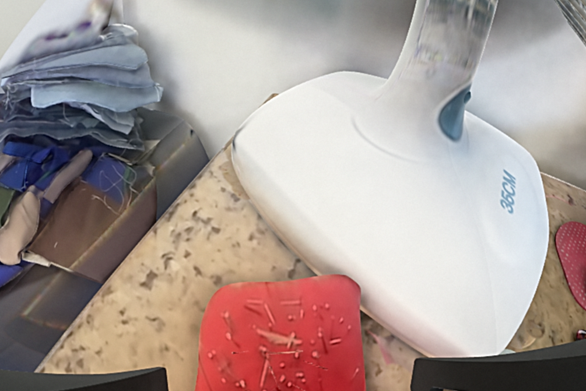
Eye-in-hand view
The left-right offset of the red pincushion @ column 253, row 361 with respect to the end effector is 1.5cm to the left.
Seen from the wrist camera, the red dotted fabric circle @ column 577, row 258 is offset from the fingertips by 26.0cm to the right.
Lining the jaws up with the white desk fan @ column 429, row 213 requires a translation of 8.3cm to the right and 6.0cm up.
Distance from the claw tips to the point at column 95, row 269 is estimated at 26.9cm.
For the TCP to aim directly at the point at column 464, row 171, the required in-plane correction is 12.0cm to the right and 8.5cm up.
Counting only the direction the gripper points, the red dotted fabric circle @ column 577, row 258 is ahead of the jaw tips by 7.1cm.
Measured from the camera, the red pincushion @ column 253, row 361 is 11.7cm away.
